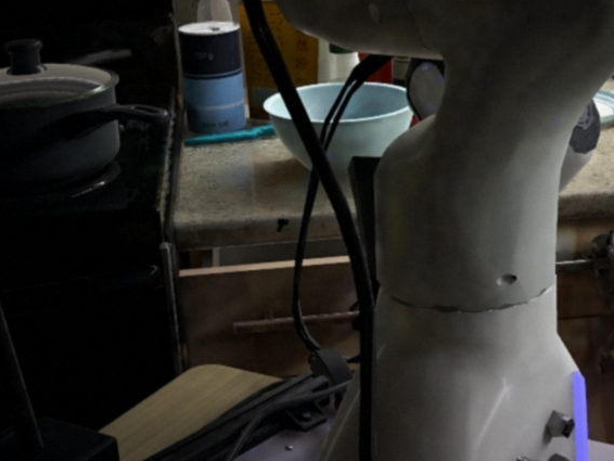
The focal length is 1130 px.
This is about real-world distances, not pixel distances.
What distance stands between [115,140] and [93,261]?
170 millimetres

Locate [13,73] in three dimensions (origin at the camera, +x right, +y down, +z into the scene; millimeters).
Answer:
(-310, -166, 1197)

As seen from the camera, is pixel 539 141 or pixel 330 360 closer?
pixel 539 141

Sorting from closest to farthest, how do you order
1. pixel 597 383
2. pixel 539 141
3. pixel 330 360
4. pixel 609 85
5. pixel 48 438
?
pixel 539 141 < pixel 48 438 < pixel 330 360 < pixel 597 383 < pixel 609 85

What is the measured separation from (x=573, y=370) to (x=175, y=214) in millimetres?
640

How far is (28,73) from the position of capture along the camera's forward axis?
119.6cm

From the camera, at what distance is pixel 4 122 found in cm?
113.9

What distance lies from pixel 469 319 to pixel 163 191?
0.583m

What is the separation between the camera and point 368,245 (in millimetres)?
990

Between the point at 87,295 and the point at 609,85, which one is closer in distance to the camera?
the point at 87,295

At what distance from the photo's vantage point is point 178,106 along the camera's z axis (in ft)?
5.185

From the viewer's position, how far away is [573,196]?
1.235 metres

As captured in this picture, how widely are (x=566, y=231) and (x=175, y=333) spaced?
461 mm

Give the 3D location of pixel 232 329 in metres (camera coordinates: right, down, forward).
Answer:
(-0.079, 0.105, 1.203)

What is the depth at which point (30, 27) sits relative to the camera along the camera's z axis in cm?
160.4

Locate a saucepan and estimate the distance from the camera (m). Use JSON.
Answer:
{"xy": [91, 140], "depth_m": 1.185}

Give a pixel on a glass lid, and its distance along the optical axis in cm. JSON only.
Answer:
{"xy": [25, 74], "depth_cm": 119.5}

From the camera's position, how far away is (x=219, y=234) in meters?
1.216

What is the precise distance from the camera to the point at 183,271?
46.83 inches
